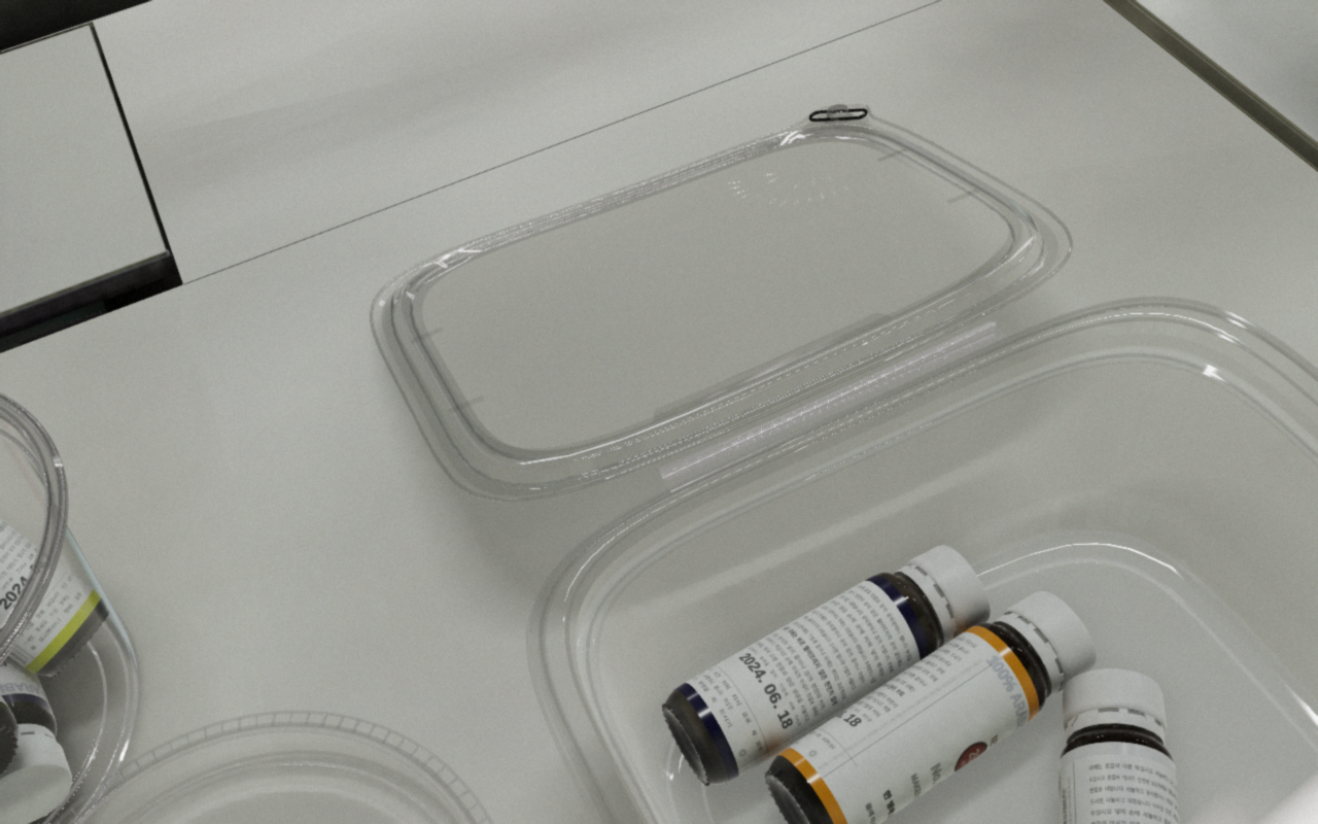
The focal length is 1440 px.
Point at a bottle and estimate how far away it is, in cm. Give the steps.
Location: (936, 742)
Edges: (783, 818), (1034, 653)
Span in the image = √((1034 - 783)² + (818 - 653)²) = 300 px
Real span ≈ 6.6 cm
Depth = focal length × real span / span in the image = 1440 × 6.6 / 300 = 31.7 cm
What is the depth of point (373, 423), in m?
0.418
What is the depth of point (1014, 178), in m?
0.456
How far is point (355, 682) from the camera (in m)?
0.362
